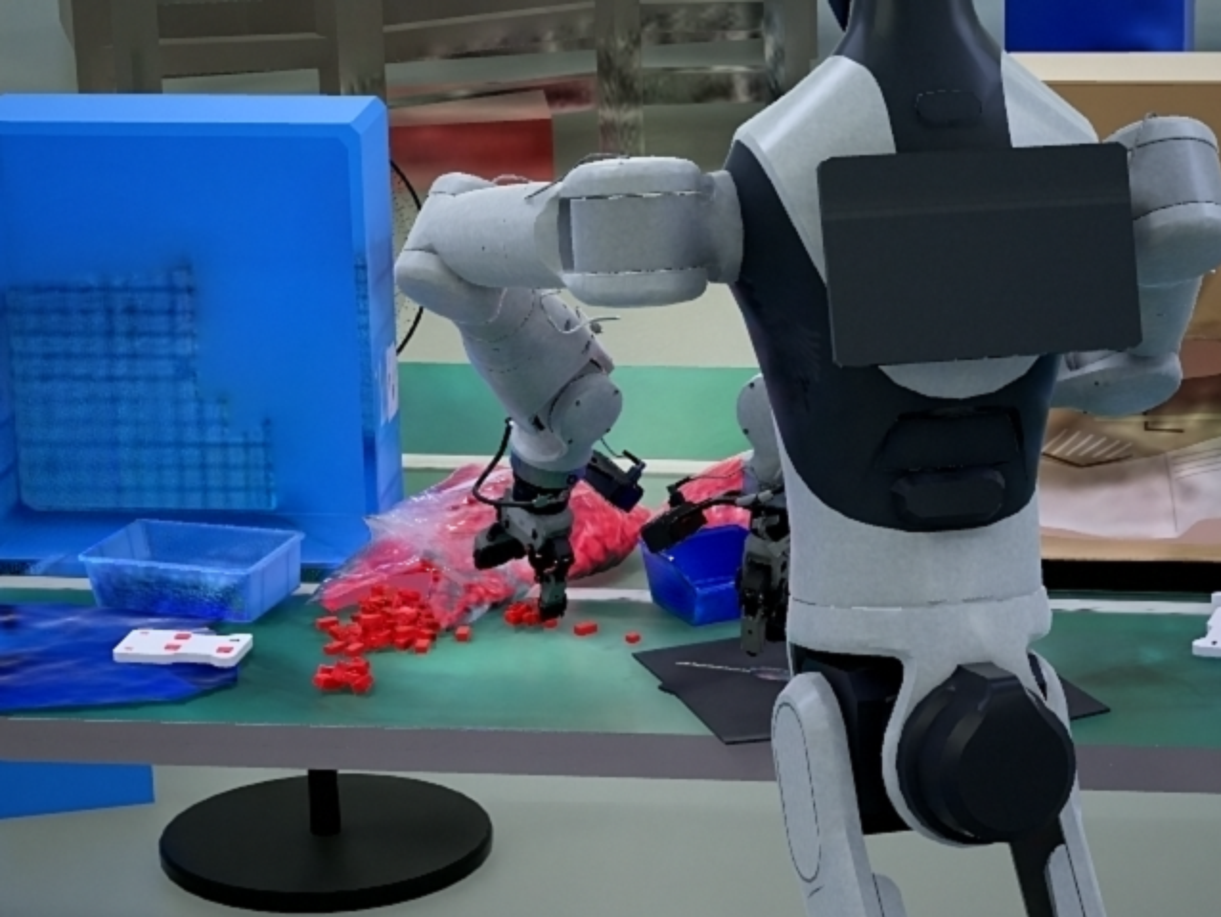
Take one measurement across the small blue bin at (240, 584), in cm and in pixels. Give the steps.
Physical size ~ 22.0 cm
Opposite edges: (84, 562), (300, 578)
Size in the image = sqrt((300 - 84)**2 + (578 - 562)**2) = 217 px
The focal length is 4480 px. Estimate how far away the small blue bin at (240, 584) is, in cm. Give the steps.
Distance = focal length * physical size / size in the image = 4480 * 22.0 / 217 = 454.2 cm
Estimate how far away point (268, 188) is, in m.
4.706
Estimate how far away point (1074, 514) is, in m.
4.593
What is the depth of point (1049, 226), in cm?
372.4
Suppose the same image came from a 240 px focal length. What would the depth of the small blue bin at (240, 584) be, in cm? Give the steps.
Distance = focal length * physical size / size in the image = 240 * 22.0 / 217 = 24.3 cm
